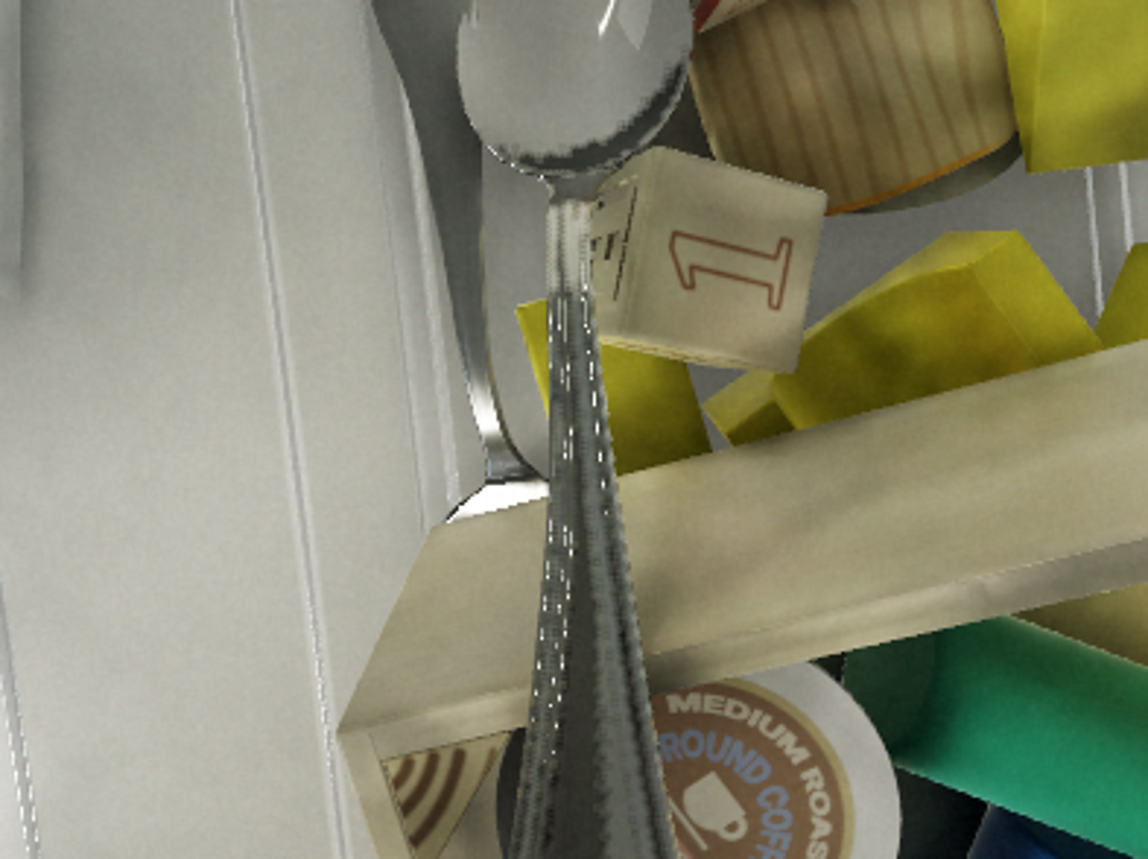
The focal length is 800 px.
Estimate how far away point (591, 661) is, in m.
0.082
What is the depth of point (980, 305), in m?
0.139
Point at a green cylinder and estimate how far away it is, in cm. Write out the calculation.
Position in the image: (1102, 778)
Opposite edges: (1072, 835), (1138, 663)
Span in pixels = √((1138 − 1072)² + (835 − 663)²) = 184 px
Real span ≈ 2.7 cm
Distance from the camera = focal length × real span / span in pixels = 800 × 2.7 / 184 = 11.7 cm
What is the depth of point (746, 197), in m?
0.123
